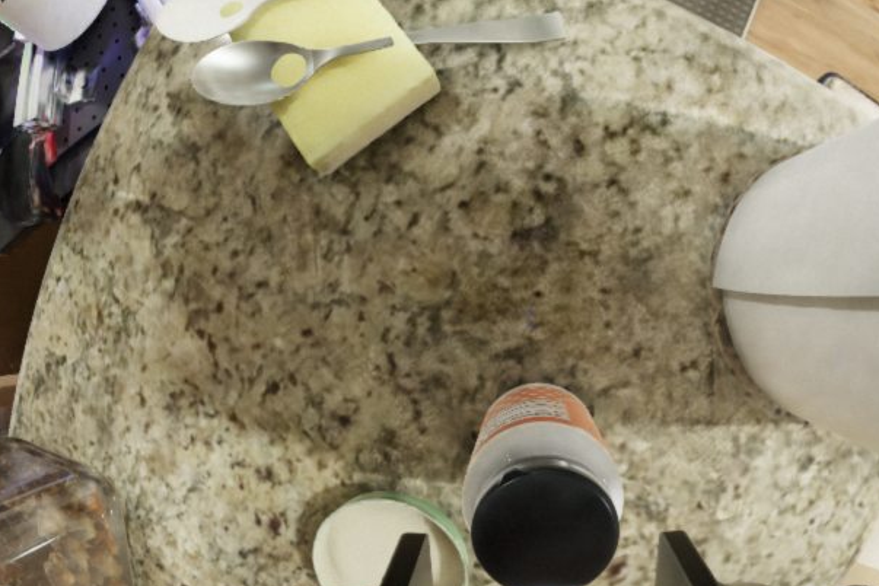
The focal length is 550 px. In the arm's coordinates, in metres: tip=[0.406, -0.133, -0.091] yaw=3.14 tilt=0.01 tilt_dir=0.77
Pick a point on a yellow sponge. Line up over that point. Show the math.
Yellow sponge: at (407, 82)
Going straight down, the gripper lands at: (541, 554)
Gap right in the image ≈ -0.055 m
Gap up in the image ≈ 0.159 m
Image right, in the arm's axes = (cos(yaw), sin(yaw)) = (cos(3.14), sin(3.14)) = (-1.000, 0.002)
Image up, in the arm's axes = (-sin(yaw), cos(yaw)) = (-0.002, -1.000)
Move = gap right · image right + gap up · image up = -0.055 · (-1.000, 0.002) + 0.159 · (-0.002, -1.000) = (0.055, -0.159) m
New position = tip + move = (0.406, -0.133) + (0.055, -0.159) = (0.461, -0.292) m
Length of the move = √(0.055² + (-0.159)²) = 0.168 m
Lined up before the move (within 0.02 m)? 0.168 ≥ 0.02, so no
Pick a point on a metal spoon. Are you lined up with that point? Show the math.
Metal spoon: at (245, 73)
Going straight down, the gripper lands at: (541, 554)
Gap right in the image ≈ -0.132 m
Gap up in the image ≈ 0.167 m
Image right, in the arm's axes = (cos(yaw), sin(yaw)) = (cos(3.14), sin(3.14)) = (-1.000, 0.002)
Image up, in the arm's axes = (-sin(yaw), cos(yaw)) = (-0.002, -1.000)
Move = gap right · image right + gap up · image up = -0.132 · (-1.000, 0.002) + 0.167 · (-0.002, -1.000) = (0.132, -0.167) m
New position = tip + move = (0.406, -0.133) + (0.132, -0.167) = (0.538, -0.300) m
Length of the move = √(0.132² + (-0.167)²) = 0.213 m
Lined up (within 0.02 m)? 0.213 ≥ 0.02, so no
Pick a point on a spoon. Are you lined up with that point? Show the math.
Spoon: at (181, 22)
Going straight down, the gripper lands at: (541, 554)
Gap right in the image ≈ -0.175 m
Gap up in the image ≈ 0.199 m
Image right, in the arm's axes = (cos(yaw), sin(yaw)) = (cos(3.14), sin(3.14)) = (-1.000, 0.002)
Image up, in the arm's axes = (-sin(yaw), cos(yaw)) = (-0.002, -1.000)
Move = gap right · image right + gap up · image up = -0.175 · (-1.000, 0.002) + 0.199 · (-0.002, -1.000) = (0.175, -0.199) m
New position = tip + move = (0.406, -0.133) + (0.175, -0.199) = (0.581, -0.332) m
Length of the move = √(0.175² + (-0.199)²) = 0.265 m
Lined up (within 0.02 m)? 0.265 ≥ 0.02, so no
